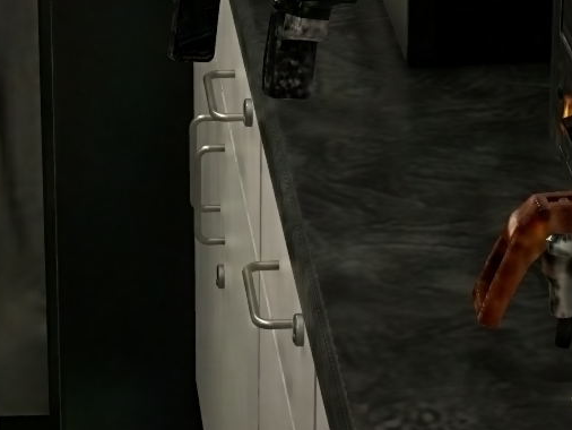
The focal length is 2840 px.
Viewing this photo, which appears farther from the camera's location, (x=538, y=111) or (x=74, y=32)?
(x=74, y=32)

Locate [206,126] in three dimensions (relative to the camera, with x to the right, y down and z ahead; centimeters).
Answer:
(-8.6, -9.6, 307.9)

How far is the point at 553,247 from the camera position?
3.870ft

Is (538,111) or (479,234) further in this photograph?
(538,111)

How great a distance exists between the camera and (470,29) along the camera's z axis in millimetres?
2314

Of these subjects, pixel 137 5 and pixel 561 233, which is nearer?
pixel 561 233

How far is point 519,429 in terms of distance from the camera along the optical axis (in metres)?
1.788

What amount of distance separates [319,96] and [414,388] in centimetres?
48.3

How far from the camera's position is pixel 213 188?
3.009 meters

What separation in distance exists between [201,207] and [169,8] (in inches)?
16.29

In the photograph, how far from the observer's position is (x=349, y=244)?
2025 millimetres

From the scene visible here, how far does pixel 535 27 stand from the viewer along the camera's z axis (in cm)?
231.9

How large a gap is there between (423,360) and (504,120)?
1.328 feet

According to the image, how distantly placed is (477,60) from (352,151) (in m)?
0.213

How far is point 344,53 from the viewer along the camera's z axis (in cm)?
235.1

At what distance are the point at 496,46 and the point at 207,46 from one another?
1017 millimetres

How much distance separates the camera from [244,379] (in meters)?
2.660

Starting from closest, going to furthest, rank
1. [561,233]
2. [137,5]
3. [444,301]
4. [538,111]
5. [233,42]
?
[561,233] → [444,301] → [538,111] → [233,42] → [137,5]

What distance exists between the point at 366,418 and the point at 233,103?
0.921 m

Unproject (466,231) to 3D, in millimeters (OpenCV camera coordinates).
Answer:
(130, 12, 2047)

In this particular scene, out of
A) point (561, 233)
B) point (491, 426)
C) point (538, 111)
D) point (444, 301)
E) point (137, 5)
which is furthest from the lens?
point (137, 5)

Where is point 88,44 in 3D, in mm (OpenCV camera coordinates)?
(-227, -196, 3262)

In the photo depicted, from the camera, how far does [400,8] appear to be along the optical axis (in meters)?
2.334
